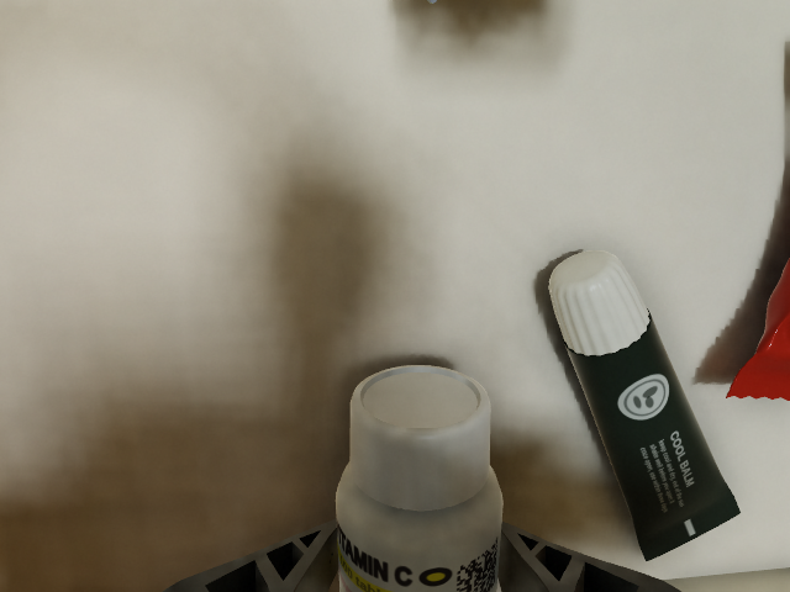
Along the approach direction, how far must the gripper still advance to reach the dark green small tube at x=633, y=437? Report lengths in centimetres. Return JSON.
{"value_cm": 0.5}

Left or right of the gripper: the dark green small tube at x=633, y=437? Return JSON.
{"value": "right"}

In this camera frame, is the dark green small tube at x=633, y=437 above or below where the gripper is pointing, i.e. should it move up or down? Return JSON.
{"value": "up"}

